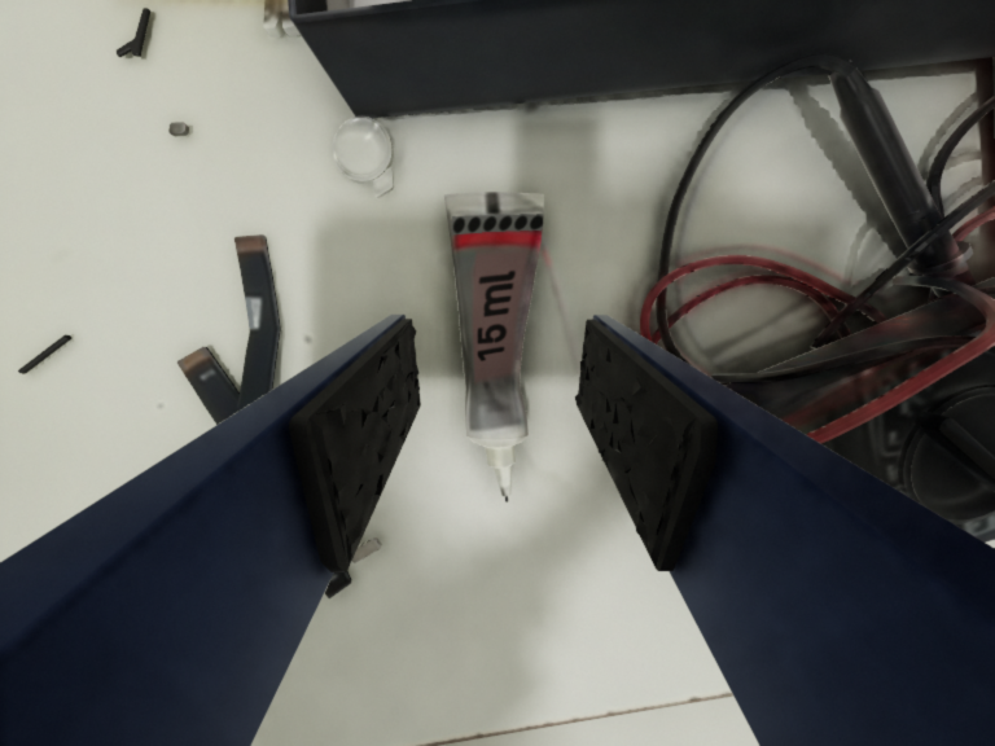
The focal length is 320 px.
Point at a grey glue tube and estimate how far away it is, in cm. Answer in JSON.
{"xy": [485, 273], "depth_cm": 10.5}
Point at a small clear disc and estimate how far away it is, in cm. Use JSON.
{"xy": [375, 154], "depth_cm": 11.0}
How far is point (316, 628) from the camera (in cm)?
12.0
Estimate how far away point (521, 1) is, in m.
0.077
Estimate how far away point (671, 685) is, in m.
0.122
